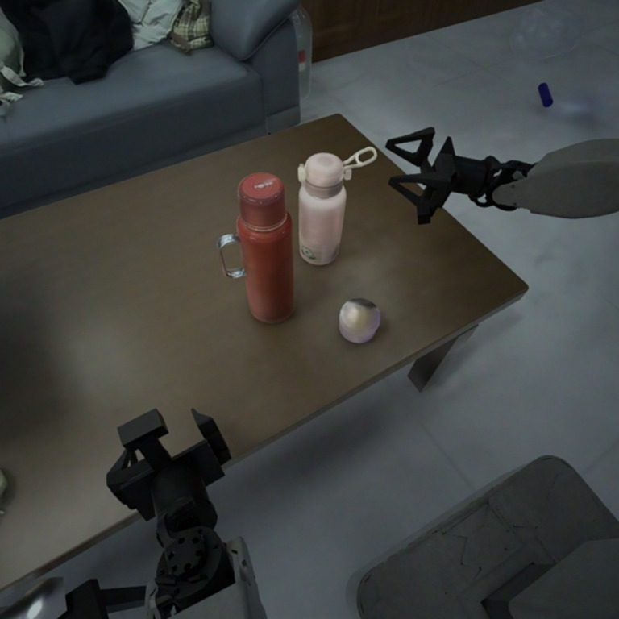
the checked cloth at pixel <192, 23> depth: 54.3 inches.
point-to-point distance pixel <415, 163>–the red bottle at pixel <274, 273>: 13.1 inches.
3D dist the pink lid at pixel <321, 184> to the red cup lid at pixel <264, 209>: 6.5 inches.
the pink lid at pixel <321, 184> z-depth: 25.0 inches.
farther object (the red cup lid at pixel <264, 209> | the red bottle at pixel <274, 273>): The red bottle.
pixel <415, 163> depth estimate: 27.8 inches.
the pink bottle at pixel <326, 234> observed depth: 28.3 inches.
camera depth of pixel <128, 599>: 27.1 inches.
